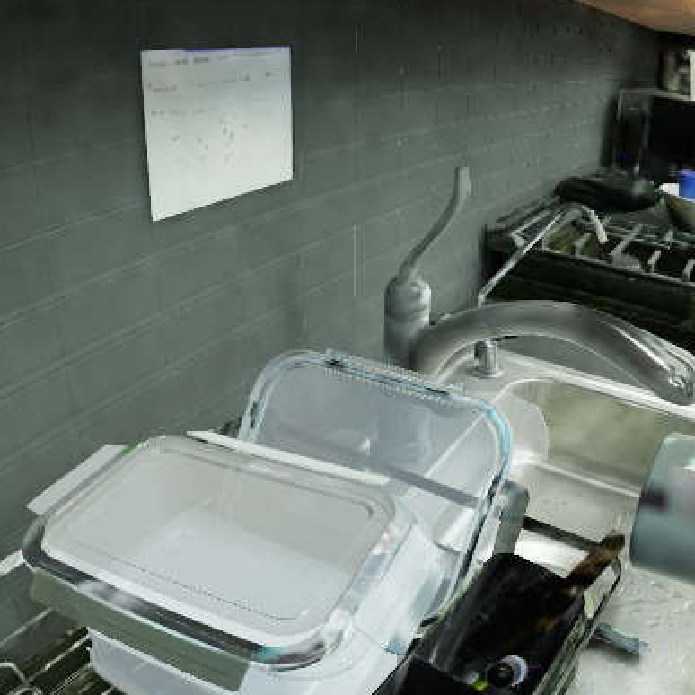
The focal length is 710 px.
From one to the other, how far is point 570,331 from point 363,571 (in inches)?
11.99

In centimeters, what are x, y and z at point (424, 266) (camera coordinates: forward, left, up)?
(94.5, -10.3, 10.9)

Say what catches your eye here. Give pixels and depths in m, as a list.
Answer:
- paper note (221, 119): 0.550 m

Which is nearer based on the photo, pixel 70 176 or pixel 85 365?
pixel 70 176

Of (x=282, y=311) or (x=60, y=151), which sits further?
(x=282, y=311)

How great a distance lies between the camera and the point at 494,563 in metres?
0.346

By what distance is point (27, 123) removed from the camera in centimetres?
40.5

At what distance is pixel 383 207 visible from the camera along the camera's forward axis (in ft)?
2.668

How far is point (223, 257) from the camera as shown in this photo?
23.60 inches

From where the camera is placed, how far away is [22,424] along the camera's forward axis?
1.486 feet

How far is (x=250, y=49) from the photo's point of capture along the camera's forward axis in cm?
55.8

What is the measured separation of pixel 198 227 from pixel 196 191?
0.102ft

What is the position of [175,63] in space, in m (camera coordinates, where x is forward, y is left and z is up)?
(0.493, 0.129, 0.213)

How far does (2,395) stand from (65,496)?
116 mm

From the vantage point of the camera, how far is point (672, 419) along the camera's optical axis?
2.544ft

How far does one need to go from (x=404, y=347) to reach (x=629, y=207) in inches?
33.40

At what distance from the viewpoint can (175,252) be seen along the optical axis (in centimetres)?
54.8

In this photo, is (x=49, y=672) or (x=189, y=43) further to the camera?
(x=189, y=43)
